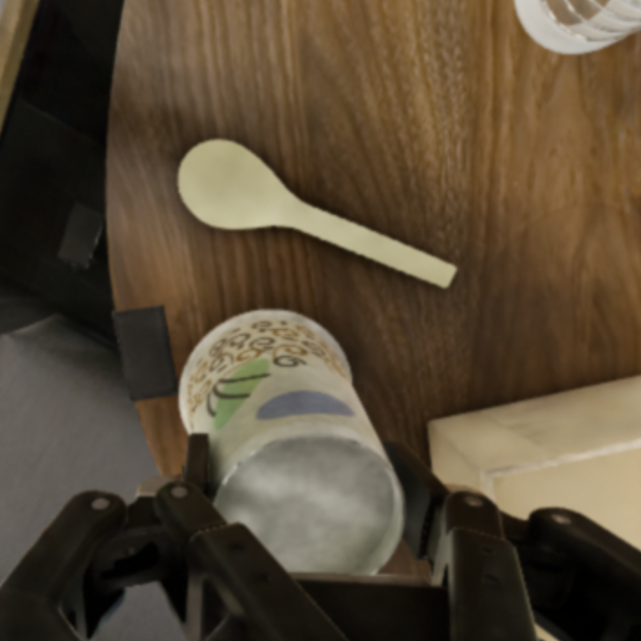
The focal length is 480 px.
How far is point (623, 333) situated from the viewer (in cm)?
30.1

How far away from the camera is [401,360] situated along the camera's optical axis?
277 millimetres

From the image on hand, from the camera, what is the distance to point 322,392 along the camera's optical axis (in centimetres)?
15.8

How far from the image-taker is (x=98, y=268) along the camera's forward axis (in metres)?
1.168

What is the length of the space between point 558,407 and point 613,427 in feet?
0.099

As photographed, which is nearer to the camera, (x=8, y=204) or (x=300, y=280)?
(x=300, y=280)

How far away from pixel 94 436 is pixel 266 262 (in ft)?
2.681

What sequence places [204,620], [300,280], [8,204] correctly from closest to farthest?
[204,620] → [300,280] → [8,204]

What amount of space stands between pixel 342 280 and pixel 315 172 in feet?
0.179

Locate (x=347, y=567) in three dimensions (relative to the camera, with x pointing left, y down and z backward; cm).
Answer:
(-0.7, 8.0, -14.8)

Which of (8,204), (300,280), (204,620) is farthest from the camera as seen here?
(8,204)

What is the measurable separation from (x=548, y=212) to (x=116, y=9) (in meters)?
1.190

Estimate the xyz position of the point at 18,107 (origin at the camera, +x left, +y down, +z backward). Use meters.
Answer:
(0.720, -0.500, -1.074)

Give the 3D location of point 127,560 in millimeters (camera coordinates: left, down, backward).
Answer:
(45, 56, -98)

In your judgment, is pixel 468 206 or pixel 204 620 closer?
pixel 204 620

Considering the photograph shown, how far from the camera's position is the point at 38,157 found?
1099 millimetres

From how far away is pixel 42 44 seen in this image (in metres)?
0.490

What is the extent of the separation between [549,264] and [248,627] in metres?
0.258

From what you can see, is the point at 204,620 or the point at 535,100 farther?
the point at 535,100

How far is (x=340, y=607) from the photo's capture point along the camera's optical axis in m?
0.082

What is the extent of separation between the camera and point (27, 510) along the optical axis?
0.866 meters

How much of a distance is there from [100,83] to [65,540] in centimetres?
81.2

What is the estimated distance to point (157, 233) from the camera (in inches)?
9.29
